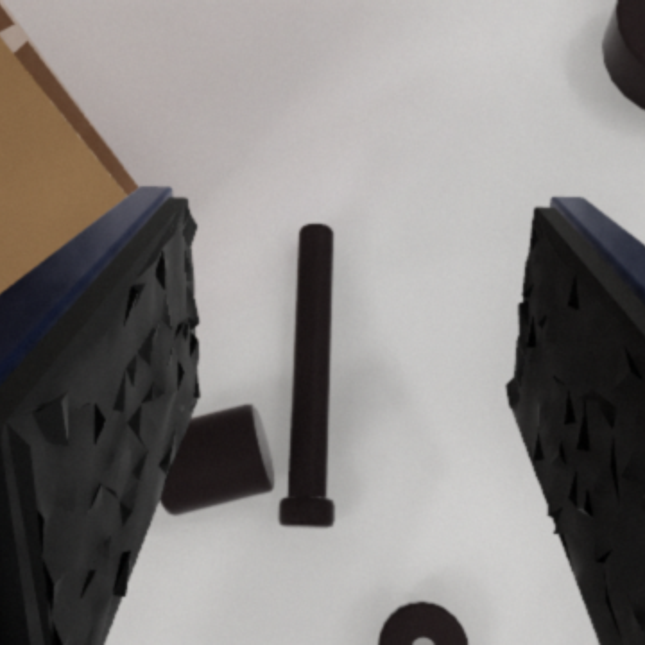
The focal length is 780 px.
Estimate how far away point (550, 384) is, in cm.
7.6
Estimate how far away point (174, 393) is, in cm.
7.8
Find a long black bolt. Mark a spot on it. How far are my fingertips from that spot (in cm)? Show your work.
Where the fingertips would meet: at (357, 305), depth: about 9.2 cm
Long black bolt: at (309, 500), depth: about 10.7 cm
Forward = object depth - fingertip depth = 10.7 - 9.2 = 1.5 cm
Right of the fingertips: about -0.6 cm
Down from the fingertips: about 2.6 cm
Straight-line distance = sqrt(forward^2 + right^2 + down^2) = sqrt(1.5^2 + (-0.6)^2 + 2.6^2) = 3.1 cm
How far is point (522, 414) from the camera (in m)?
0.087
